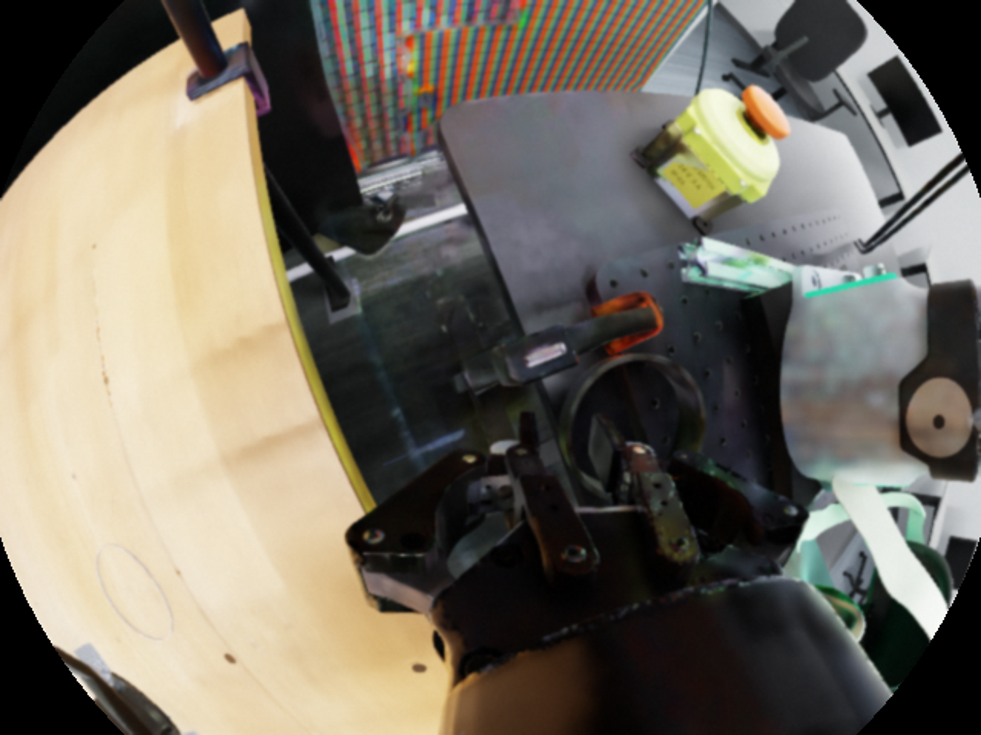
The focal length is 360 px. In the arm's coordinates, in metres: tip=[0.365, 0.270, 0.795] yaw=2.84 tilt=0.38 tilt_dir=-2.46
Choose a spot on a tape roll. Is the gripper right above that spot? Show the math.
Tape roll: pixel (688, 415)
Where the gripper would land: (444, 394)
Offset right in the picture: about 0.080 m
Offset up in the picture: about 0.007 m (measured parallel to the ground, though from here the point appears below the landing spot)
Picture right, in the arm's axes = (cos(yaw), sin(yaw)) = (cos(2.84), sin(2.84)) = (-0.955, 0.297)
Picture up, in the arm's axes = (-sin(yaw), cos(yaw)) = (-0.297, -0.955)
Move = offset right * picture right + offset up * picture up = 0.080 * (-0.955, 0.297) + 0.007 * (-0.297, -0.955) = (-0.078, 0.017) m
New position = tip + move = (0.365, 0.270) + (-0.078, 0.017) = (0.287, 0.287) m
Length of the move = sqrt((-0.078)^2 + 0.017^2) = 0.080 m
Lined up (within 0.02 m)? 0.080 >= 0.02, so no
